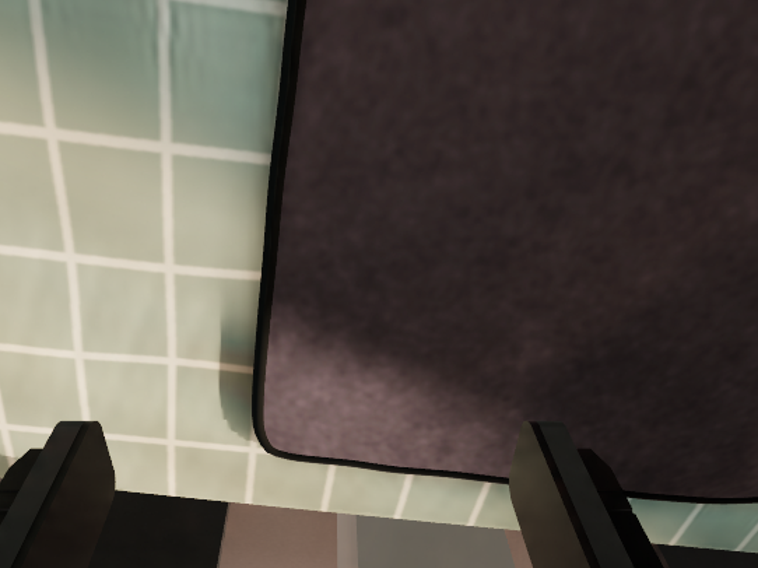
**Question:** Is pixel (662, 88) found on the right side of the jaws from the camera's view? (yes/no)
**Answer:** Yes

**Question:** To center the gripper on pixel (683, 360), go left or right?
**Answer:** Right

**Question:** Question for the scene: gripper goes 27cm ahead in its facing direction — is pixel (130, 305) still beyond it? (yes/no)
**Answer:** No

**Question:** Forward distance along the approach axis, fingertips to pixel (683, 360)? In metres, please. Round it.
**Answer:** About 0.11m

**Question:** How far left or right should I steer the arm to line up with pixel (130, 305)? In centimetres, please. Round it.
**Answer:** Left by 8cm

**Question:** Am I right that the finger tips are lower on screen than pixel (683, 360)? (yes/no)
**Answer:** Yes

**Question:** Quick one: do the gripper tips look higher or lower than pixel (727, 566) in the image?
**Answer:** Higher

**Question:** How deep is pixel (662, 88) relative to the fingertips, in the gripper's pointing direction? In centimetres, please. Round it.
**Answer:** About 11cm

